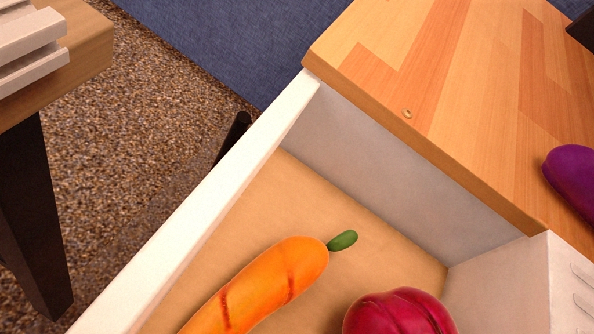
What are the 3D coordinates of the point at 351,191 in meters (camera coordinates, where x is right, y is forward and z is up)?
(0.037, 0.249, -0.017)

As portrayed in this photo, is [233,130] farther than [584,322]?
Yes

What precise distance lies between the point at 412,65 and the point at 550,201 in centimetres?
11.5

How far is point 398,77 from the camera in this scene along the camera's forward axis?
8.37 inches

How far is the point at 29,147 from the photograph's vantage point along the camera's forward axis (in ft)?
0.673

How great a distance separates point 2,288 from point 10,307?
0.029m

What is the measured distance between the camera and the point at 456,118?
0.217 metres

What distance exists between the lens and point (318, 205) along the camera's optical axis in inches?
9.45

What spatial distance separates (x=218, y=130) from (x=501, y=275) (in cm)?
67.6

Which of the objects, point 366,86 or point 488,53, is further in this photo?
point 488,53

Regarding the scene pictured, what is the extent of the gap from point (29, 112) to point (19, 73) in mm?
30

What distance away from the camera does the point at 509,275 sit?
203mm

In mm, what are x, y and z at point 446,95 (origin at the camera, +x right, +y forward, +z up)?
(93, 226, 44)

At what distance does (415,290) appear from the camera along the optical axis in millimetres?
183

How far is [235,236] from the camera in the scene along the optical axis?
0.208 m

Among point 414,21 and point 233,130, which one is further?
point 233,130

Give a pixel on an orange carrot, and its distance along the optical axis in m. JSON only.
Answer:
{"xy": [276, 280], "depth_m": 0.168}

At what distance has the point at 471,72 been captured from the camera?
0.847 feet
